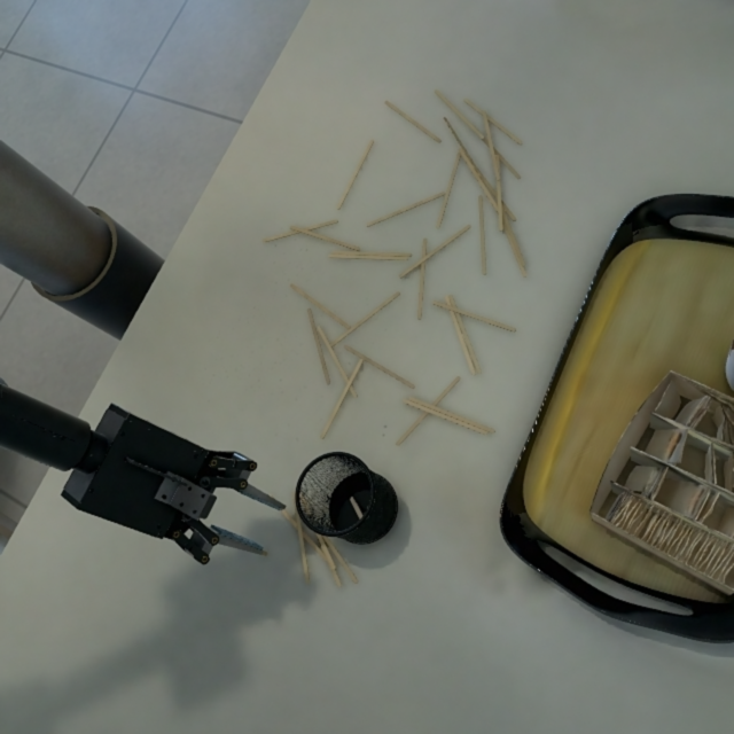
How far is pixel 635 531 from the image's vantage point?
784 millimetres

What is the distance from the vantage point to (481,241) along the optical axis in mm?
1004

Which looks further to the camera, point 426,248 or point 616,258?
point 426,248

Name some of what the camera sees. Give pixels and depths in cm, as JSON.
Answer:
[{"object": "black mesh cup", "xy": [379, 514], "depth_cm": 87.8}]

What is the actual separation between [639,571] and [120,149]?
6.761 ft

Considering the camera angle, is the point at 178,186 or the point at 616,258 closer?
the point at 616,258

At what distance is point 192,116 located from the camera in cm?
236.5

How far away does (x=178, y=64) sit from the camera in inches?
96.28

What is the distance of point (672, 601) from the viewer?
80.5 cm

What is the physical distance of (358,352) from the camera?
1.010 metres

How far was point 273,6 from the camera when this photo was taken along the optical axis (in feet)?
7.866

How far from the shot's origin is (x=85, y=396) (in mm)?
2177

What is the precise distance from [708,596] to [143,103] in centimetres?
217.4

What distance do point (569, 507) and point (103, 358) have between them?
162.6 cm

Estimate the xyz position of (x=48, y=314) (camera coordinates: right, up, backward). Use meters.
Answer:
(-0.902, 0.148, -2.304)

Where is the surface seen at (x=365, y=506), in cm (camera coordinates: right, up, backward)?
(-0.2, -16.2, -94.6)

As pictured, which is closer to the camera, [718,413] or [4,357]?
[718,413]

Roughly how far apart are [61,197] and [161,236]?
1.174 meters
